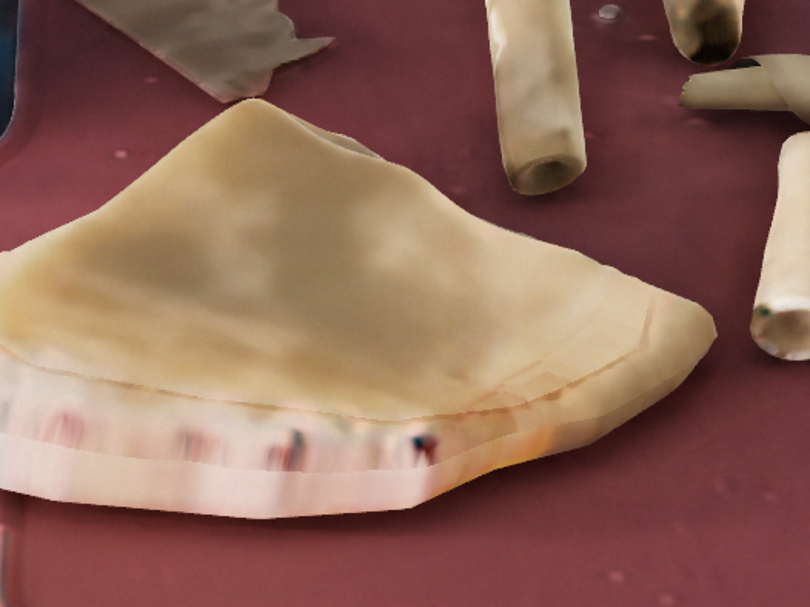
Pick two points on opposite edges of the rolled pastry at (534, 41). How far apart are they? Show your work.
Physical size ~ 1.2 cm
Endpoints: (489, 47), (572, 37)
Apparent size = sqrt((572 - 489)**2 + (47 - 37)**2) = 84 px
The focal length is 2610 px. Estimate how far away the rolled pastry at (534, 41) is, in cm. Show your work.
Distance from the camera = focal length * physical size / apparent size = 2610 * 1.2 / 84 = 37.3 cm
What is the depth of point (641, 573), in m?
0.297
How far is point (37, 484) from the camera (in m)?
0.301
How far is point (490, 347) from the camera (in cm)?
31.4
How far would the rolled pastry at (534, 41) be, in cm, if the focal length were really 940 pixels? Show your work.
Distance from the camera = focal length * physical size / apparent size = 940 * 1.2 / 84 = 13.4 cm
